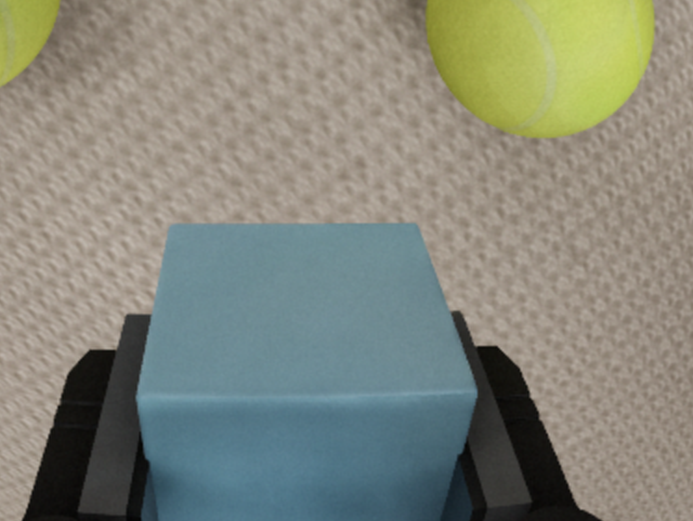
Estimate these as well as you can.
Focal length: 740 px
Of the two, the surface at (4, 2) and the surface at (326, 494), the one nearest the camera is the surface at (326, 494).
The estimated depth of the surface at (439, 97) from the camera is 246mm.
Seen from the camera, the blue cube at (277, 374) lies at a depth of 75mm.
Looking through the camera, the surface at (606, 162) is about 266mm away.
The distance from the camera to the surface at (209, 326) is 81mm.
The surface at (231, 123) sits 245mm from the camera.
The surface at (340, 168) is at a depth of 258mm.
